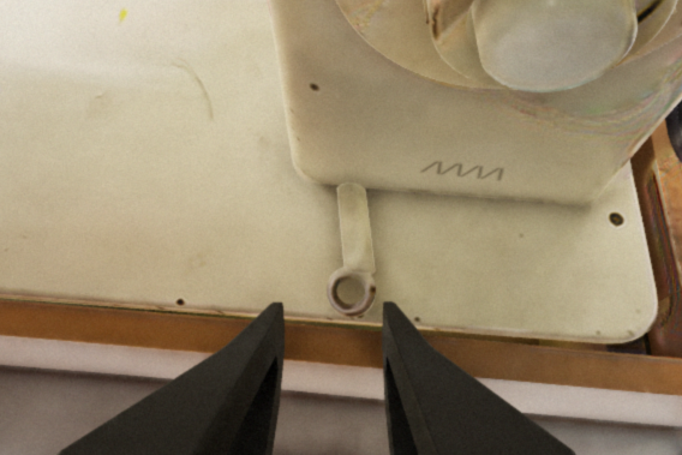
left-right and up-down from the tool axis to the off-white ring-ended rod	0.5 centimeters right, then 1.5 centimeters up
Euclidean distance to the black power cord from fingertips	15.0 centimeters
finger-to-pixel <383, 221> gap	4.0 centimeters
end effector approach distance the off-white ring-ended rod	2.9 centimeters
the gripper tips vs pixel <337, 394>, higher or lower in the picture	higher
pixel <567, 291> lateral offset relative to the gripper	7.1 centimeters right
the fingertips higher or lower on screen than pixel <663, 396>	higher
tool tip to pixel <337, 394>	8.4 centimeters
